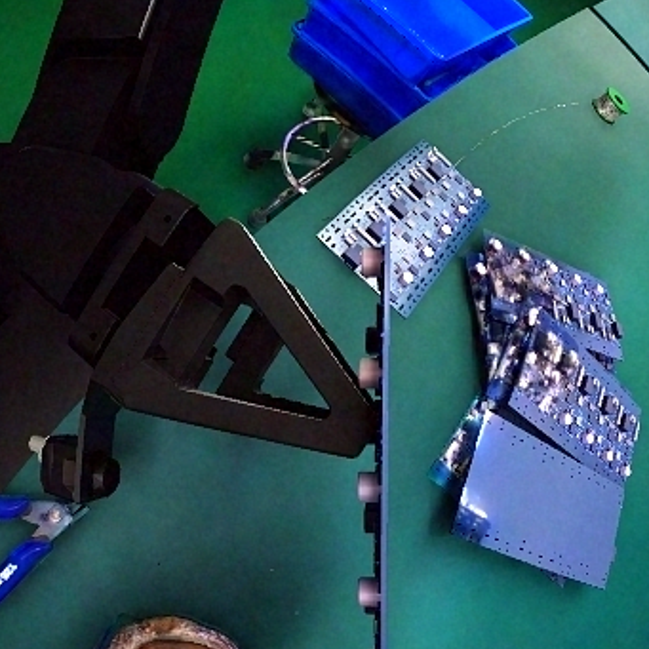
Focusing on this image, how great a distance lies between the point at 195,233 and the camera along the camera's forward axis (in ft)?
0.60

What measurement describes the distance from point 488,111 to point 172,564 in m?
0.60

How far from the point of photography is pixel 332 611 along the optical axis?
12.28 inches

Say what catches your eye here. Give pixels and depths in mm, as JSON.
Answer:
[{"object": "stool", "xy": [351, 139], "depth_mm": 1046}, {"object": "blue circuit board", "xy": [434, 198], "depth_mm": 473}, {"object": "blue handled cutting pliers", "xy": [23, 564], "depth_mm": 245}]

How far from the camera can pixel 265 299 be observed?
0.15 metres

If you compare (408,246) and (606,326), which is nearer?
(408,246)

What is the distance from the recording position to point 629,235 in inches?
23.95

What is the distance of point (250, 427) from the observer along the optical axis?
0.15 m

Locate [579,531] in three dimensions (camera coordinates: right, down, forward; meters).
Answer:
(0.218, 0.181, 0.362)

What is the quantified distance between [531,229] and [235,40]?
4.383 ft

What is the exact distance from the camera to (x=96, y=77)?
198 mm

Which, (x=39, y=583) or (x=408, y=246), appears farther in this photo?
(x=408, y=246)

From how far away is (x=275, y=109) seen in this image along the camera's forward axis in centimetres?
138.3

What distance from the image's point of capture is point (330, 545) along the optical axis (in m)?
0.33

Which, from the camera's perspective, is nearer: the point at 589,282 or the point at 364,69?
the point at 589,282

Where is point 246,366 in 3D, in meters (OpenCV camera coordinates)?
(-0.037, 0.020, 0.234)

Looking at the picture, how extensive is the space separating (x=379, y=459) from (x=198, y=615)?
21.4cm

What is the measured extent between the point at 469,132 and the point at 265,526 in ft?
1.56
